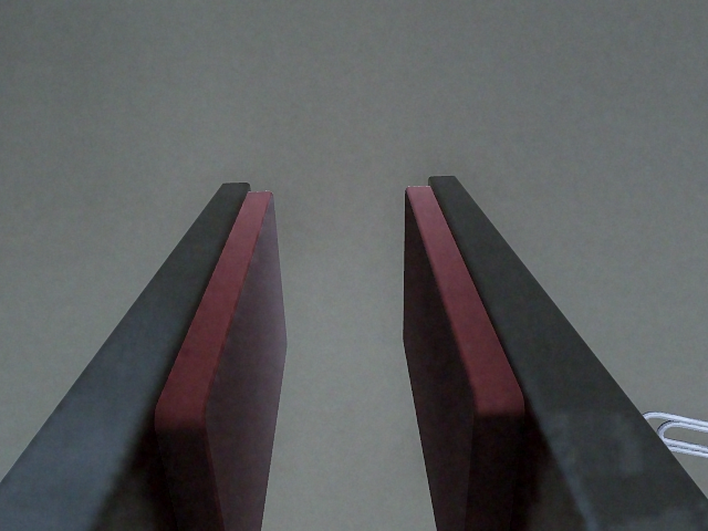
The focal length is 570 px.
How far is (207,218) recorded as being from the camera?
6.1cm

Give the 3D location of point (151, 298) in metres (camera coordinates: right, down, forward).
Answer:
(-0.016, 0.003, 0.046)

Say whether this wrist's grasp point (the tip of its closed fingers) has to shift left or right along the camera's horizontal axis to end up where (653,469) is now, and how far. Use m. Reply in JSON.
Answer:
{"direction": "right", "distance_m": 0.016}

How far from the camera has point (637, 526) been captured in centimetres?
2.6

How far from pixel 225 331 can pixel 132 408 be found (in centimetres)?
1.0

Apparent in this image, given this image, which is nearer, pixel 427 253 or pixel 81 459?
pixel 81 459

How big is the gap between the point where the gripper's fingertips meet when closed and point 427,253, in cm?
2.5

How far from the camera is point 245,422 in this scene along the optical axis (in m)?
0.05

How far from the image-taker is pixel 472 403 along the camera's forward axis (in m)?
0.04

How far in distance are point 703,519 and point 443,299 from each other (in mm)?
23

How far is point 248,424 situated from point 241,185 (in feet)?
0.10

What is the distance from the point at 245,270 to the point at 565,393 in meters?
0.03

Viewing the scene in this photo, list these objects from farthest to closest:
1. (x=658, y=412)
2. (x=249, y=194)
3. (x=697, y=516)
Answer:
(x=658, y=412), (x=249, y=194), (x=697, y=516)

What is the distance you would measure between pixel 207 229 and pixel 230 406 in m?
0.02

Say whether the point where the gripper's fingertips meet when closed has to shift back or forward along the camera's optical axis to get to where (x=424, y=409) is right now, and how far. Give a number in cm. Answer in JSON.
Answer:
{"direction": "back", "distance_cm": 1.7}

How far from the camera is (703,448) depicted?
11.4 cm

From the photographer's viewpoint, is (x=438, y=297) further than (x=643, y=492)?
Yes

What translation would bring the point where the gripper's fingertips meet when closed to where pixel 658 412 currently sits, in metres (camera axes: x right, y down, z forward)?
(0.060, 0.027, 0.033)

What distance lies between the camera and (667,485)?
2.8cm

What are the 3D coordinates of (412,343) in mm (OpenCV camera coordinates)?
(7, 9, 69)

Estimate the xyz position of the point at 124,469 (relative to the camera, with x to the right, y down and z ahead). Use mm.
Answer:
(-12, 11, 30)

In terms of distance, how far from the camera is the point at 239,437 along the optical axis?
45 millimetres

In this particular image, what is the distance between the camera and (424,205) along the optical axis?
65mm

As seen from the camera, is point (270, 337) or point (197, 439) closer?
point (197, 439)

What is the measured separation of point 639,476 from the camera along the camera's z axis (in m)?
0.03

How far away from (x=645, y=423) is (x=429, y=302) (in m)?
0.02

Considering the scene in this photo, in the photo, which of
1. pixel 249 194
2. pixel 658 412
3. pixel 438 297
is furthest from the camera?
pixel 658 412
